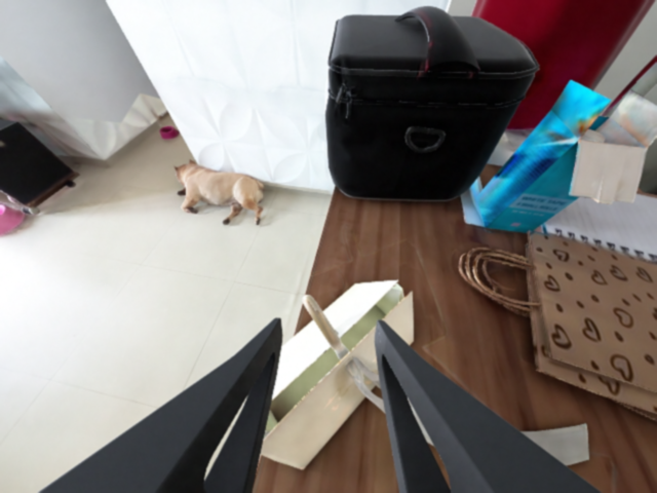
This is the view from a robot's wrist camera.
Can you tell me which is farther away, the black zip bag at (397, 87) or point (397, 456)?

the black zip bag at (397, 87)

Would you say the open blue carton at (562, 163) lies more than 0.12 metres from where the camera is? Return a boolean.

true

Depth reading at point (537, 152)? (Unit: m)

0.215 metres

